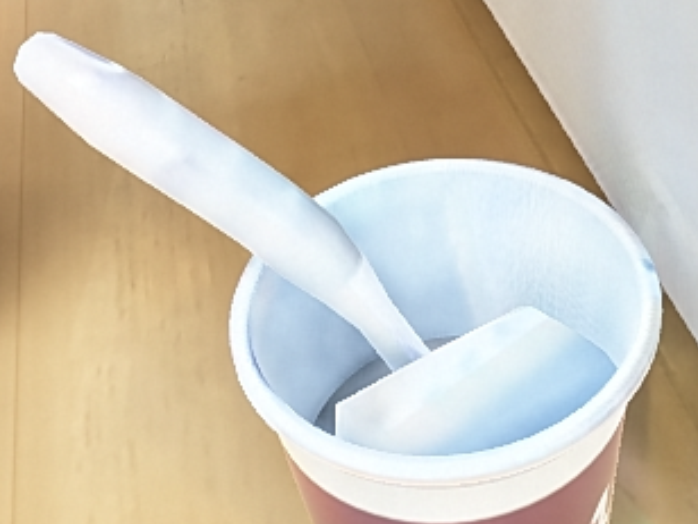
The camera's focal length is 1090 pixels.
| the dish brush located at (112, 107) z distance from camera (meters) | 0.30 |
| Euclidean the point at (234, 332)–the point at (343, 284) (meters) | 0.04 |
| d(the point at (569, 318), the dish brush located at (112, 107)) (meters) | 0.18 |
| the point at (524, 409) depth (from camera) (meters) | 0.34 |
| the point at (397, 373) depth estimate (meters) | 0.36 |
| the point at (234, 332) depth value (meters) | 0.33 |
| more distant of the point at (597, 373) / the point at (318, 400) | point at (318, 400) |
| the point at (343, 284) distance from lens (meters) | 0.34 |
